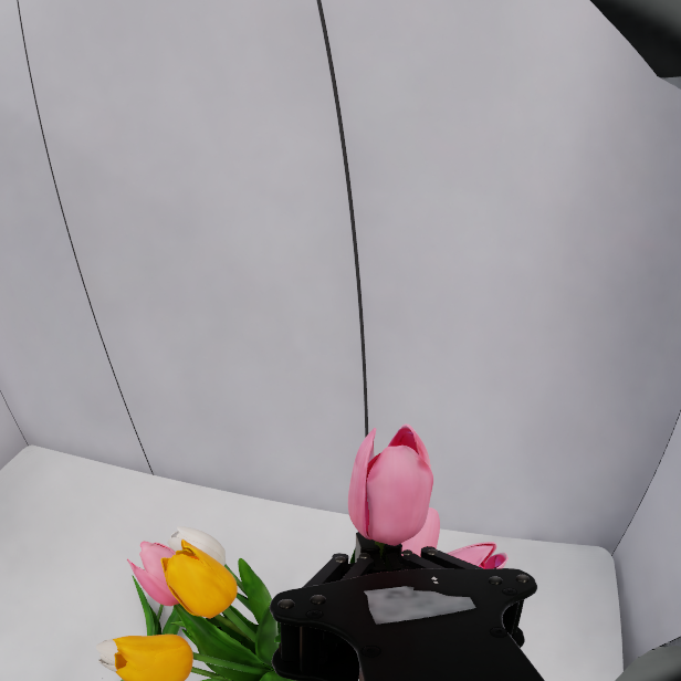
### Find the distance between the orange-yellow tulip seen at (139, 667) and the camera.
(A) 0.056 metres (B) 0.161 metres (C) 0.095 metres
B

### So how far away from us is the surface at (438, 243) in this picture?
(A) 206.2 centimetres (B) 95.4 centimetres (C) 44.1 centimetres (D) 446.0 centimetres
C

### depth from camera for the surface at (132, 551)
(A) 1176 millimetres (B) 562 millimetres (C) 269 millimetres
B

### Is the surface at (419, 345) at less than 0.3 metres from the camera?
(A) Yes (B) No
B

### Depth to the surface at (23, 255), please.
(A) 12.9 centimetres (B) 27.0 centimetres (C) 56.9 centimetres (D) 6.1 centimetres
C

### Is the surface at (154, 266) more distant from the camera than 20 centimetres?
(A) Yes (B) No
A

